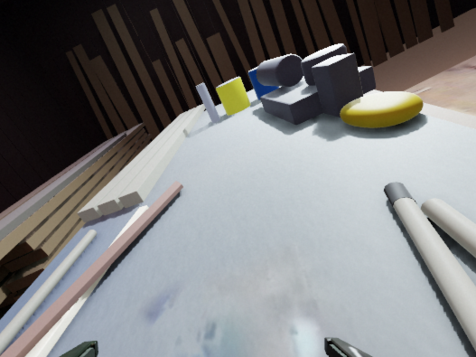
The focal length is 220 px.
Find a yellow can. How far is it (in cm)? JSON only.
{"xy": [230, 97], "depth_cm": 82.3}
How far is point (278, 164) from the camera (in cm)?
36.3
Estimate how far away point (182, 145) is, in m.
0.78
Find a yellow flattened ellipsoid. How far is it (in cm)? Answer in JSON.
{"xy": [373, 107], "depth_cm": 32.3}
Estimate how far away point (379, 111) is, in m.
0.31
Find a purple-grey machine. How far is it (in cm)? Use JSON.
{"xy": [327, 93], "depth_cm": 41.7}
